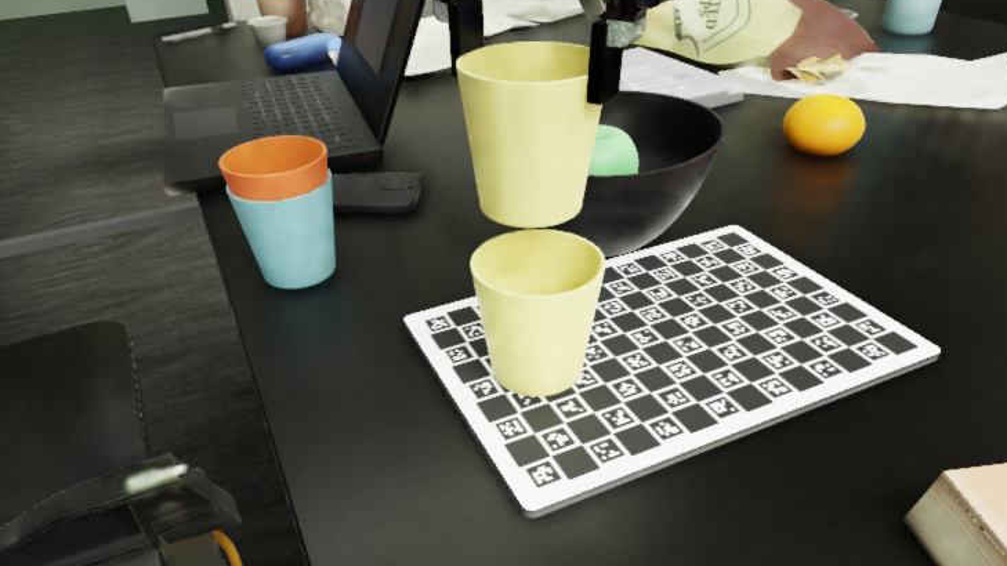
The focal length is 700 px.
Question: Give an estimate of the overall length of the yellow cup at <515, 162>.
Answer: 10.4 centimeters

Question: What's the minimum gripper opening that fits around the yellow cup at <515, 162>?
Answer: 6.7 centimeters

Question: What's the camera depth reading for the yellow cup at <515, 162>?
Answer: 35.3 centimeters

